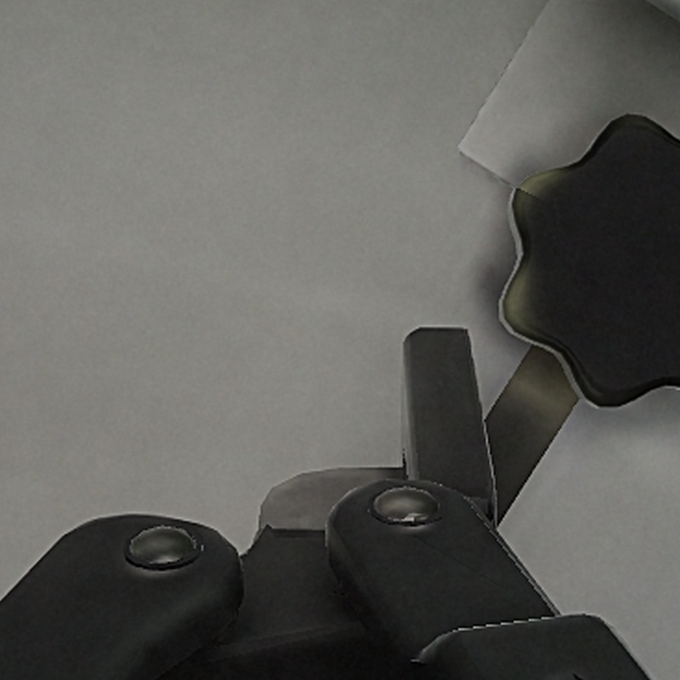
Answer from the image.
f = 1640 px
farther-by pixel 675,121 vs pixel 183,660: 8.4 centimetres.
pixel 320,503 or pixel 647,84 in front: Pixel 320,503.
pixel 61,586 depth value: 11.2 centimetres.
depth of pixel 546,278: 18.4 centimetres.
